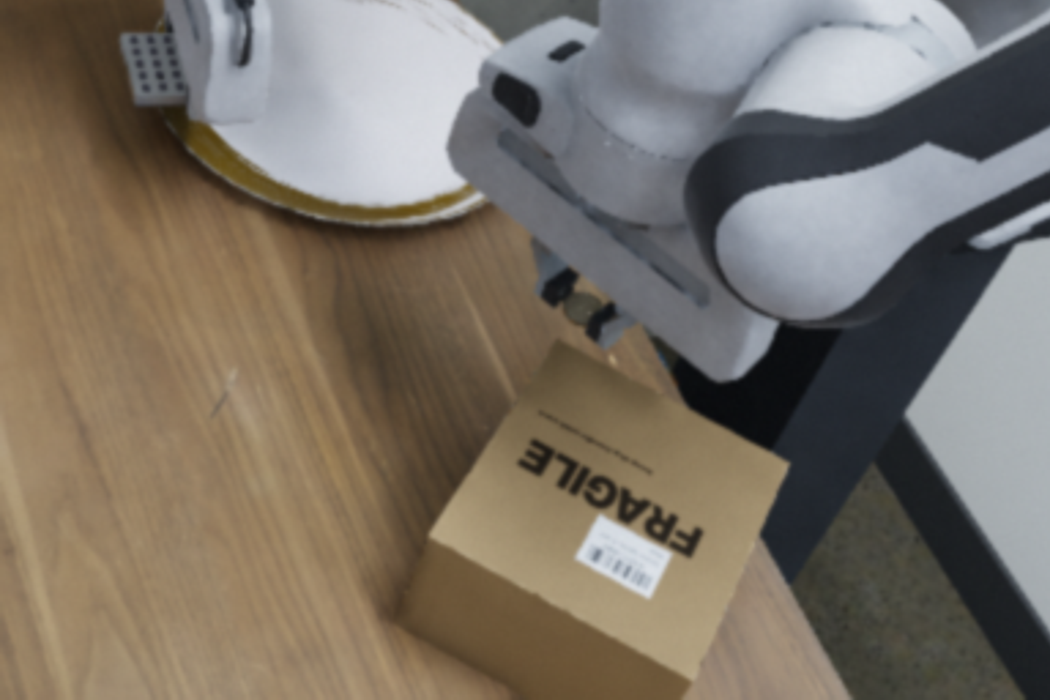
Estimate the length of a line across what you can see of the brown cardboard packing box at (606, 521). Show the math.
Physical size ≈ 17.4 cm
Endpoints: (516, 691), (672, 400)
Apparent size = √((672 − 516)² + (691 − 400)²) = 330 px
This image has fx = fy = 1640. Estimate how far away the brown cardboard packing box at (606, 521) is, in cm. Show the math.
Distance = focal length × physical size / apparent size = 1640 × 17.4 / 330 = 86.5 cm
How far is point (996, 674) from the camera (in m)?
2.049
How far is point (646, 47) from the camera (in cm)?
72.4
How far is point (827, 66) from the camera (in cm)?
68.6
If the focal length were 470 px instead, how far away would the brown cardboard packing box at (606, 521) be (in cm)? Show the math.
Distance = focal length × physical size / apparent size = 470 × 17.4 / 330 = 24.8 cm
